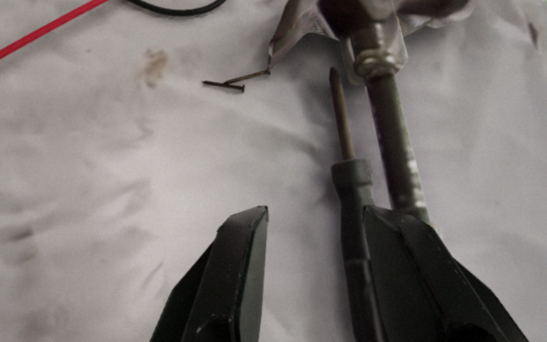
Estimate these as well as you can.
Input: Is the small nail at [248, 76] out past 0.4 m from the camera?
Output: no
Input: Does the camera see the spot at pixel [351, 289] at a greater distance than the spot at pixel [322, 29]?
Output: no
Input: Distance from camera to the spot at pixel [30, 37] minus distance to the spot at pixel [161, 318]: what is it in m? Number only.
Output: 0.099
